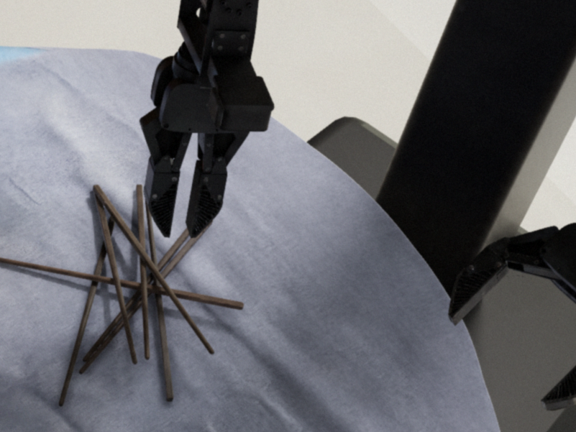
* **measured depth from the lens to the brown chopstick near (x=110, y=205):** 1.47 meters
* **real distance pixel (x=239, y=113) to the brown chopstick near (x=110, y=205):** 0.34 meters
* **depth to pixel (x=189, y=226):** 1.36 meters
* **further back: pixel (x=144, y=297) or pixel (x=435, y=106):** pixel (x=435, y=106)
